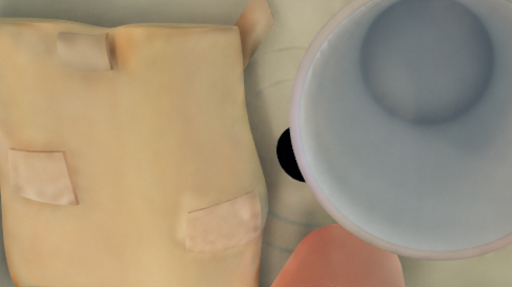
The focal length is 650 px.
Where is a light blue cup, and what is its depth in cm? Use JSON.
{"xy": [410, 86], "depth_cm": 17.4}
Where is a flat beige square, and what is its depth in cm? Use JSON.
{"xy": [130, 201], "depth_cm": 17.5}
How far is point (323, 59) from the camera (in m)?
0.120
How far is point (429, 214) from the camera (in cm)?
12.7
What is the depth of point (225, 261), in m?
0.177
